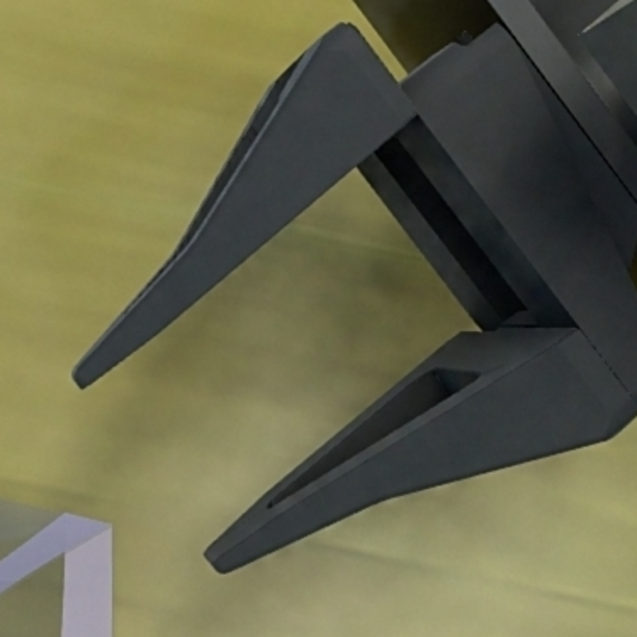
Question: Farther one, the surface at (561, 106) or the surface at (469, 279)?
Answer: The farther one is the surface at (469, 279).

Question: How far apart are the surface at (323, 135) and the surface at (461, 461) in real space, point to point? Give it in cm.
Answer: Just about 6.2 centimetres.

Question: What distance is the surface at (281, 107) from the camera at? Give it in cm.
Answer: I'd estimate 26.3 centimetres.

Question: What's the distance between the surface at (469, 279) and the surface at (496, 146)? Give it in cm.
Answer: It comes to 5.0 centimetres.

Question: Straight-line distance, the surface at (281, 107) to the surface at (578, 369)? Give it in cm.
Answer: About 6.8 centimetres, straight-line.

Question: Checking: how far is the surface at (461, 461) from my camera right now? Give it in cm.
Answer: Looks like 27.5 centimetres.

Question: Depth reading at the surface at (578, 369)? Give it in cm.
Answer: Close to 26.9 centimetres.

